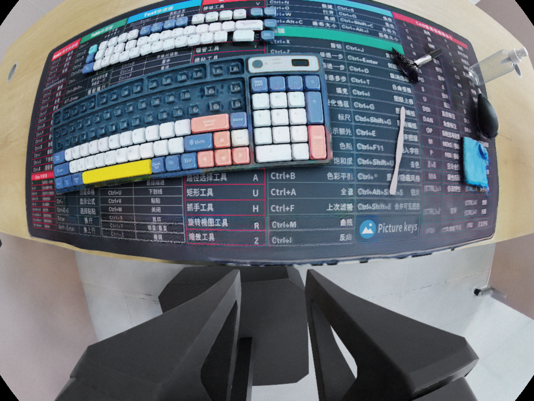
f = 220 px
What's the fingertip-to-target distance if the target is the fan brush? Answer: 32.5 cm
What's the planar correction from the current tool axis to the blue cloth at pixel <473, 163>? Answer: 31.5 cm to the right and 4.8 cm up
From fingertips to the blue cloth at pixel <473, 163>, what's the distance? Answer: 35.4 cm
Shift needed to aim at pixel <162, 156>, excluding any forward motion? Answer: 12.2 cm to the left and 4.2 cm up
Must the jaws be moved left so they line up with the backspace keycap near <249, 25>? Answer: yes
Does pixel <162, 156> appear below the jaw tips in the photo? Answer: no
